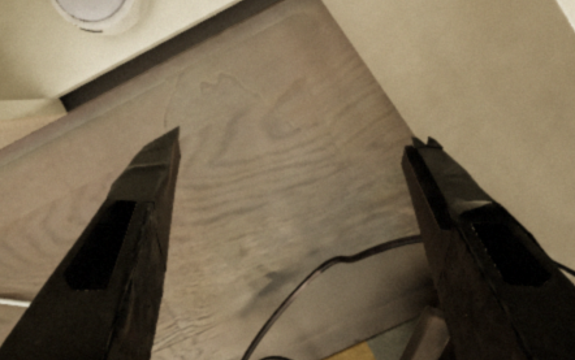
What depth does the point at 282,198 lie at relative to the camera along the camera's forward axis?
0.607 meters

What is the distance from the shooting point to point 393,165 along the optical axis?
605mm

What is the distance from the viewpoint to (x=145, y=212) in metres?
0.088

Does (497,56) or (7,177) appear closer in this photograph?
(497,56)

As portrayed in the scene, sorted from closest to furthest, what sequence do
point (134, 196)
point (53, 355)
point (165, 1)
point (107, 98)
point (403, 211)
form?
1. point (53, 355)
2. point (134, 196)
3. point (165, 1)
4. point (107, 98)
5. point (403, 211)

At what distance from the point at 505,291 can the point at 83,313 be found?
2.67 inches

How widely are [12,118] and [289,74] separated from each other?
0.335 m

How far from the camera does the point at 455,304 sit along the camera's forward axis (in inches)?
3.57

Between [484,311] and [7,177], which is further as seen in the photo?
[7,177]

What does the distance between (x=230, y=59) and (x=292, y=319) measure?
37.3 centimetres

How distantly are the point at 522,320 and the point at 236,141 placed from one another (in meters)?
0.534

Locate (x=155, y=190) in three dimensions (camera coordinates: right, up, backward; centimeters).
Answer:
(-2.9, -0.2, -9.4)

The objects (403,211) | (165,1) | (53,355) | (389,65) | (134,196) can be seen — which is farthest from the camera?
(403,211)

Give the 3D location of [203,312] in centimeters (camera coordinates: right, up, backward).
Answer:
(-12.2, -19.1, -63.6)

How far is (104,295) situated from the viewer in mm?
71

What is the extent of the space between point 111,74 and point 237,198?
0.236 meters

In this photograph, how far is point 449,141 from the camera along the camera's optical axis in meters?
0.367

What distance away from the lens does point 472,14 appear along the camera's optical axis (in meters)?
0.203

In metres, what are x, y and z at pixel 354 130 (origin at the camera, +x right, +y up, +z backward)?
(0.088, 0.066, -0.593)

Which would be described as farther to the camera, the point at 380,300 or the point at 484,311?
the point at 380,300

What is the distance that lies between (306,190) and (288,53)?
183 millimetres

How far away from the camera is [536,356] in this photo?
0.066m

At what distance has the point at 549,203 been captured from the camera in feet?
0.890
